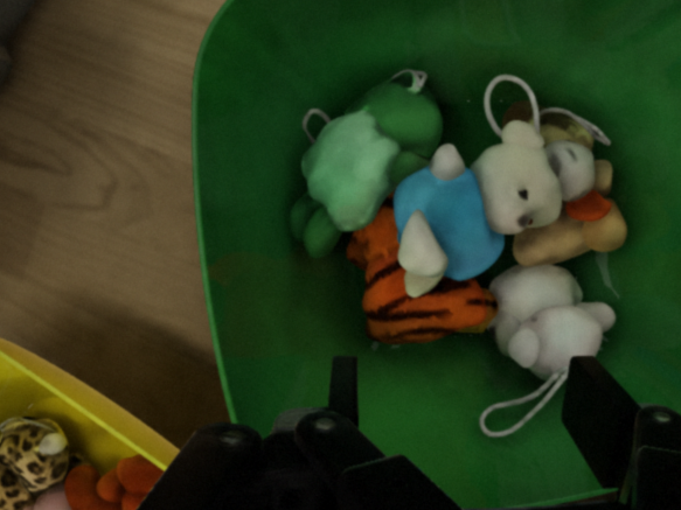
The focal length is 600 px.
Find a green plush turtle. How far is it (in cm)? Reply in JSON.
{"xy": [340, 197], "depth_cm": 21.8}
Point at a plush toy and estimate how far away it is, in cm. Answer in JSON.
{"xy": [516, 175], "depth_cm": 20.6}
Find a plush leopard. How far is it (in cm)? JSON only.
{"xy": [22, 442], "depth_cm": 25.1}
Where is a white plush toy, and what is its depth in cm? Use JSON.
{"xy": [548, 341], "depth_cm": 22.5}
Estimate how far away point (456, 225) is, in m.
0.201
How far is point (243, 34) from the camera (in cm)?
18.8
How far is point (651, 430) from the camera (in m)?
0.112
